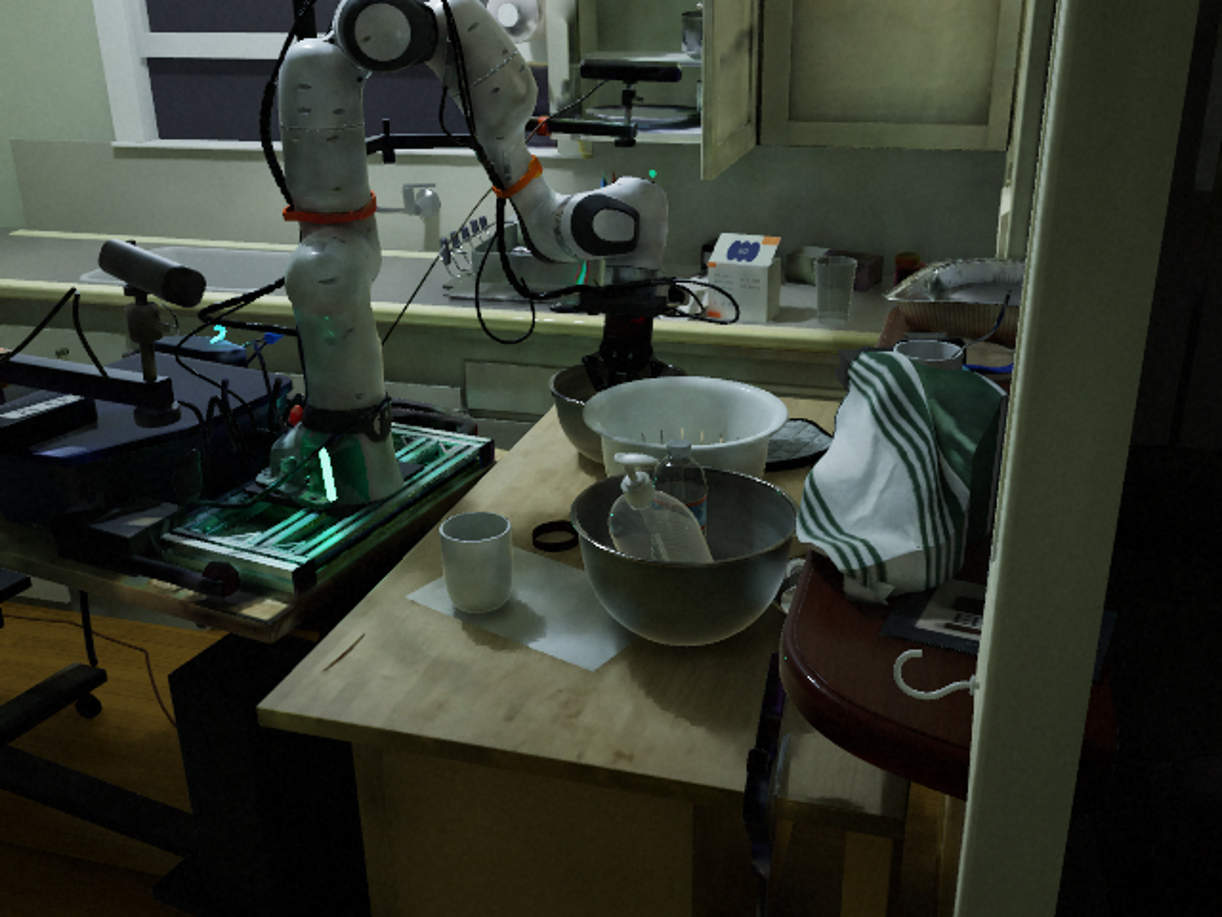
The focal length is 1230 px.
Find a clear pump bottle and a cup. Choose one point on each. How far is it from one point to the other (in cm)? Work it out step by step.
Clear pump bottle: pixel (667, 520), depth ≈ 123.3 cm
Cup: pixel (470, 551), depth ≈ 138.3 cm
Difference in the image plane ≈ 21.9 cm
Depth difference = 138.3 − 123.3 = 15.0 cm
Straight-line distance = √(difference in the image plane² + depth difference²) = √(21.9² + 15.0²) = 26.5 cm
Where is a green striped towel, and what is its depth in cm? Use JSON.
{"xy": [890, 461], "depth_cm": 118.3}
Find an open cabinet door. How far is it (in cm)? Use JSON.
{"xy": [726, 44], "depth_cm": 224.2}
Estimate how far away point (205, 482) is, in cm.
183.9
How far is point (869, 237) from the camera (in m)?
2.86
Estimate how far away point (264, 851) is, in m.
1.97
